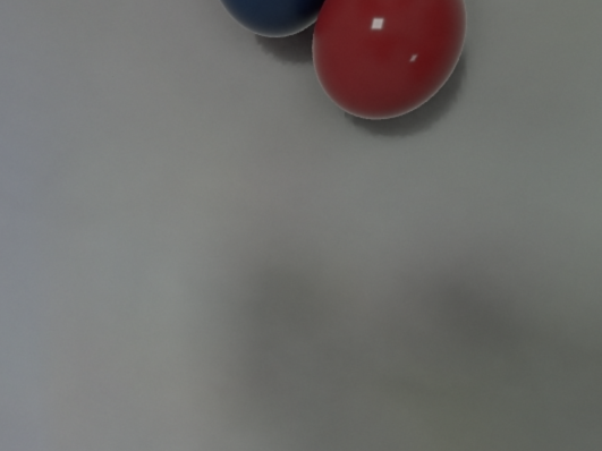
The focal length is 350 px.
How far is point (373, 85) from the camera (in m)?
0.078
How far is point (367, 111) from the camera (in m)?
0.086
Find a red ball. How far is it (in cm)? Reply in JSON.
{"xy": [378, 19], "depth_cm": 7.1}
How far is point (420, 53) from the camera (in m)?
0.072
